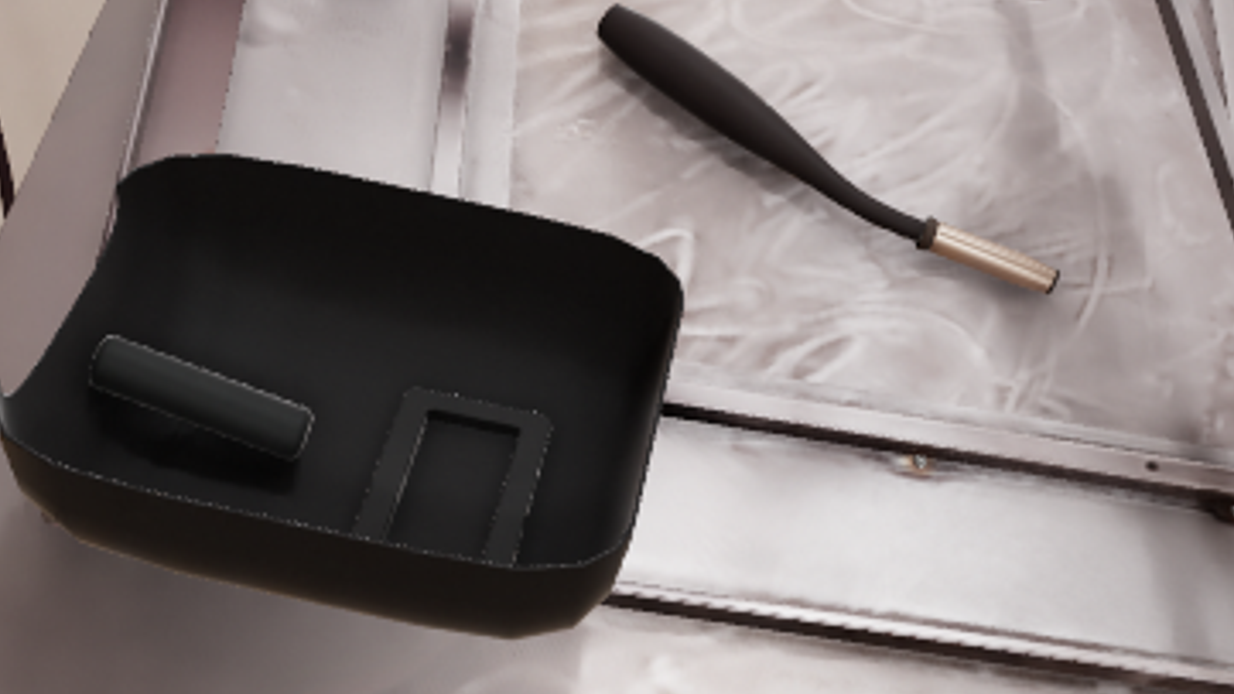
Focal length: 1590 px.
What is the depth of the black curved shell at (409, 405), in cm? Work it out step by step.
Real span ≈ 27.3 cm
Opposite edges: (58, 328), (648, 458)
Apparent span = √((648 - 58)² + (458 - 328)²) = 604 px
Distance = focal length · real span / apparent span = 1590 · 27.3 / 604 = 71.9 cm
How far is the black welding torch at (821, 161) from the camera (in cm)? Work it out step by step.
Real span ≈ 29.4 cm
Opposite edges: (598, 21), (1028, 290)
Apparent span = √((1028 - 598)² + (290 - 21)²) = 507 px
Distance = focal length · real span / apparent span = 1590 · 29.4 / 507 = 92.2 cm
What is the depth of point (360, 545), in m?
0.614
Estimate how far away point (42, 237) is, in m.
0.820
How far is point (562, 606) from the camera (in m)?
0.637
